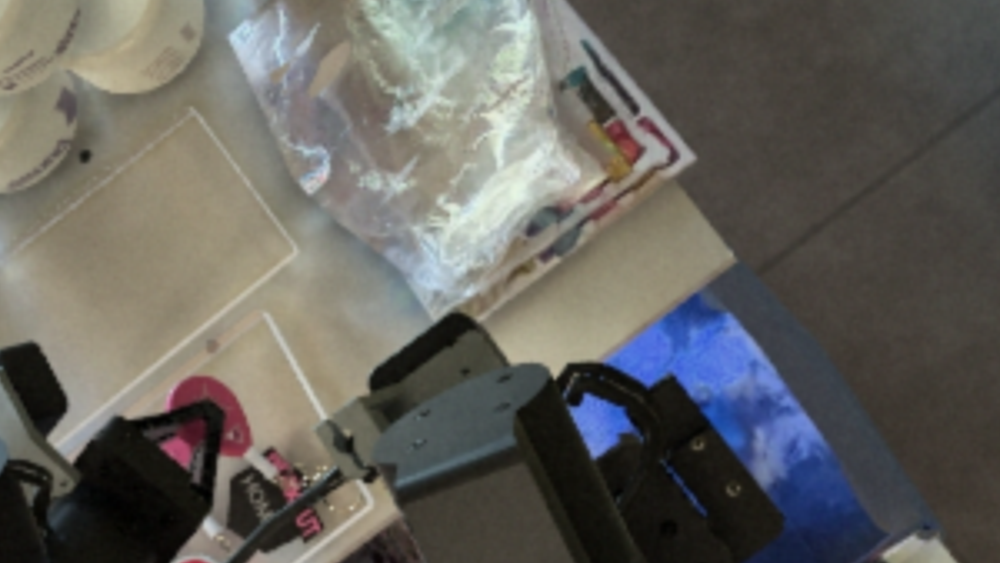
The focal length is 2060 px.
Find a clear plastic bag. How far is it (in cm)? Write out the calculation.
Location: (415, 168)
Edge pixels: (286, 160), (543, 44)
Size in pixels = √((543 - 286)² + (160 - 44)²) = 282 px
Actual size ≈ 15.7 cm
Depth = focal length × actual size / size in pixels = 2060 × 15.7 / 282 = 114.7 cm
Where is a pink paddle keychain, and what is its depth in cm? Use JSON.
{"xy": [211, 384], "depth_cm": 109.2}
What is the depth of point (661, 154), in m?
1.10
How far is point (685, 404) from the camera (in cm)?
70.1
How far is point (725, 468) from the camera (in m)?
0.70
